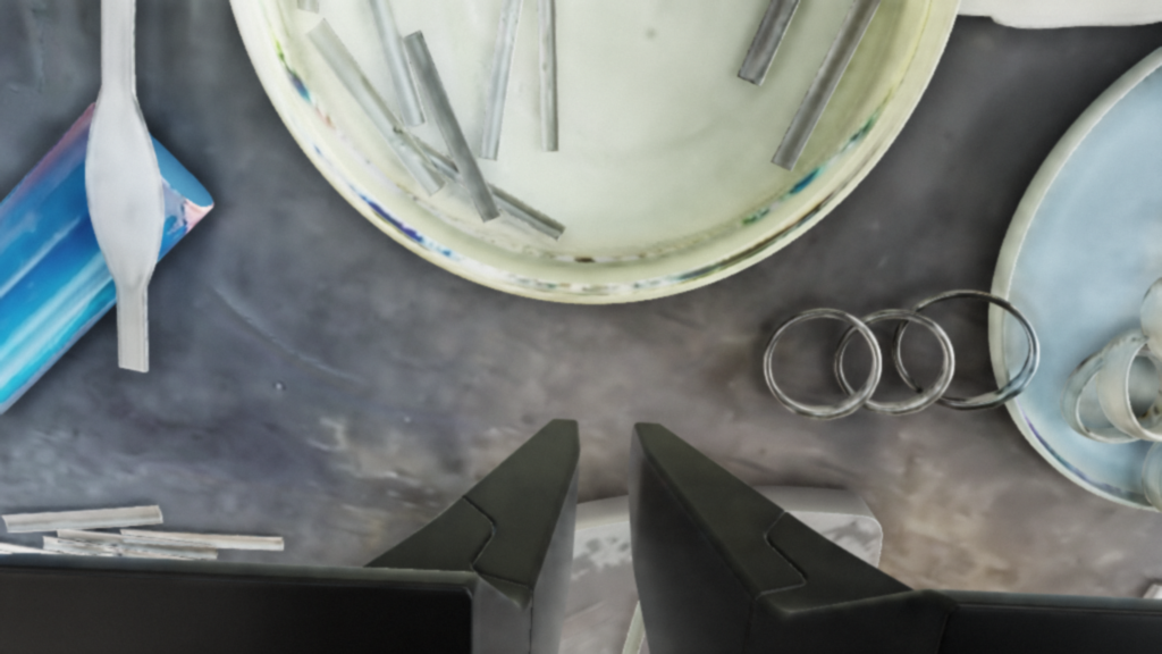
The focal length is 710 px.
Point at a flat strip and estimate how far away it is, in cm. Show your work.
Pixel: (140, 547)
Opposite edges: (57, 535), (217, 552)
Span in the image = √((217 − 57)² + (552 − 535)²) = 161 px
True span ≈ 3.3 cm
Depth = focal length × true span / span in the image = 710 × 3.3 / 161 = 14.6 cm
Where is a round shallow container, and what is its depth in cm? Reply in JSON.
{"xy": [646, 93], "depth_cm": 12.0}
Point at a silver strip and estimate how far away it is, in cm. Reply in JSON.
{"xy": [544, 43], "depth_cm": 11.6}
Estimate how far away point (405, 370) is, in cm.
14.0
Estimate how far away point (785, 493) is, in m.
0.146
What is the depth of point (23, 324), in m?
0.125
